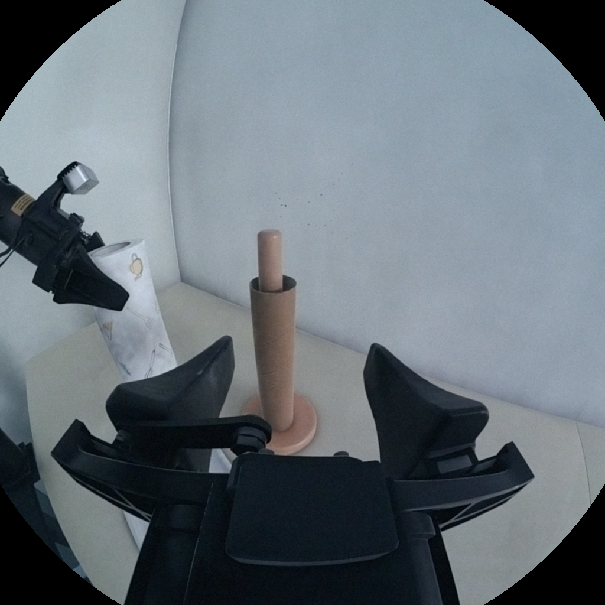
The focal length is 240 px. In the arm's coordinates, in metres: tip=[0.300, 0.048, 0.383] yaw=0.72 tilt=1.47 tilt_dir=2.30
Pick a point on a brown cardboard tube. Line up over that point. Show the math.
Brown cardboard tube: at (272, 323)
Where the gripper would land: (296, 502)
Error right in the image ≈ -0.031 m
Error up in the image ≈ 0.113 m
Image right, in the arm's axes = (cos(yaw), sin(yaw)) = (cos(0.72), sin(0.72)) = (0.752, 0.659)
Image up, in the arm's axes = (-sin(yaw), cos(yaw)) = (-0.659, 0.752)
Move = error right × image right + error up × image up = -0.031 × (0.752, 0.659) + 0.113 × (-0.659, 0.752) = (-0.098, 0.065) m
New position = tip + move = (0.300, 0.048) + (-0.098, 0.065) = (0.202, 0.113) m
Distance to move = √((-0.098)² + 0.065²) = 0.118 m
Lined up already (within 0.02 m)? 0.118 ≥ 0.02, so no
